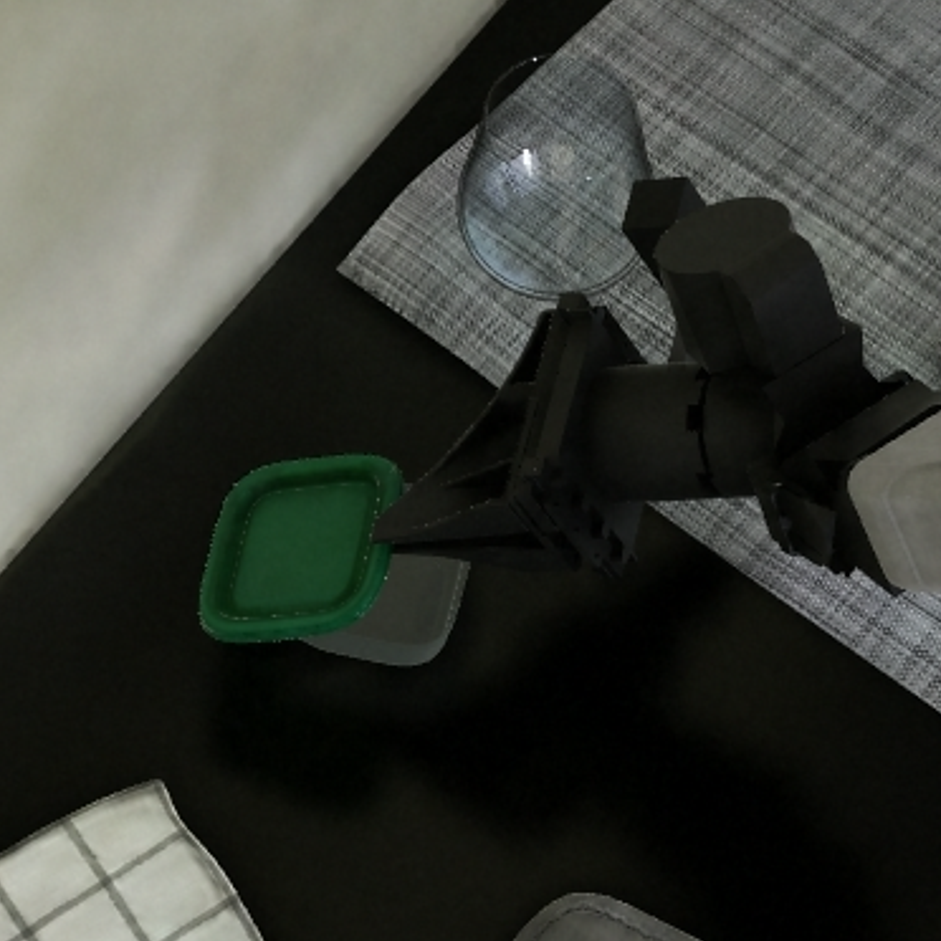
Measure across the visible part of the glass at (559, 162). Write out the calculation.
Real span ≈ 11.0 cm
Endpoints: (535, 298), (579, 56)
Apparent span = sqrt((579 - 535)^2 + (298 - 56)^2) = 246 px
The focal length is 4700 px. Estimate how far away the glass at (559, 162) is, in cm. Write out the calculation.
Depth = focal length * real span / apparent span = 4700 * 11.0 / 246 = 210.2 cm
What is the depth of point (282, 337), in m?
2.137
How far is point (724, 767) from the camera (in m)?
2.038
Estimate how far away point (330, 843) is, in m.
2.016
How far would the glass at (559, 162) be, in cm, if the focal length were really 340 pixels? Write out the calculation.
Depth = focal length * real span / apparent span = 340 * 11.0 / 246 = 15.2 cm
